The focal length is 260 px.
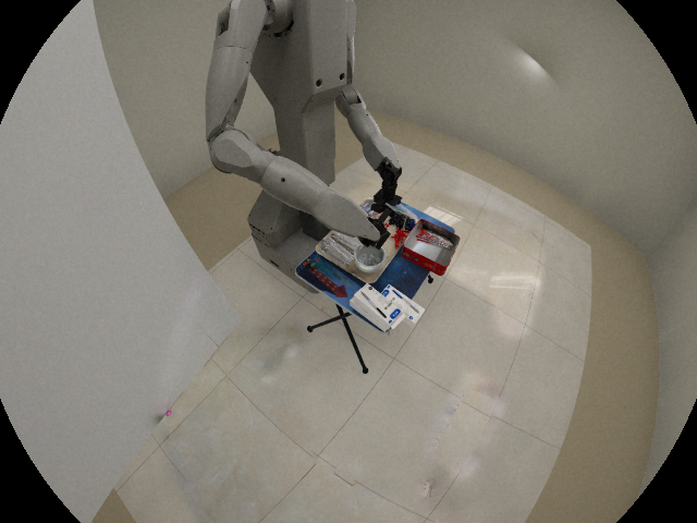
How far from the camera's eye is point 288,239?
1.354 metres

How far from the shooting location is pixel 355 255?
0.930 m

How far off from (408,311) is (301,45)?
0.902 m

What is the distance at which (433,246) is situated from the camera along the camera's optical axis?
3.360 ft

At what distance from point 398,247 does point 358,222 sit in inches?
16.54

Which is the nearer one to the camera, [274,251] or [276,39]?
[276,39]

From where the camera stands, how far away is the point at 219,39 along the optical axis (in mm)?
424

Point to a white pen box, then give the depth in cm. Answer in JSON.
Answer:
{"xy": [376, 299], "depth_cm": 79.7}

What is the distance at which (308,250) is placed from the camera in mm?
1308

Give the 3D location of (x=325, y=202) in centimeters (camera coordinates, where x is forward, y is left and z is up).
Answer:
(61.5, 5.7, 14.5)

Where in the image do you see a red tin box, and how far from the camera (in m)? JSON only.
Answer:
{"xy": [436, 257], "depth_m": 0.989}

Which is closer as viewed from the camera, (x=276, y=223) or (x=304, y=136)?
(x=304, y=136)

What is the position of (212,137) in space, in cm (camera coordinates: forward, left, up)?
(54.5, 34.7, 31.6)

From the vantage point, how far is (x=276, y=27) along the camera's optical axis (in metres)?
0.517

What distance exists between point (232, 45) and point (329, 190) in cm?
47.3

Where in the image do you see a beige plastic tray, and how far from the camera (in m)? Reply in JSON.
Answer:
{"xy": [390, 250], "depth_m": 1.013}

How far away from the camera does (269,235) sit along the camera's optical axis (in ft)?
4.086

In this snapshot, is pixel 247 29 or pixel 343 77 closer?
pixel 247 29

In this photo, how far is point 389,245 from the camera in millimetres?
1026

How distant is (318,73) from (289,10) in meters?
0.234
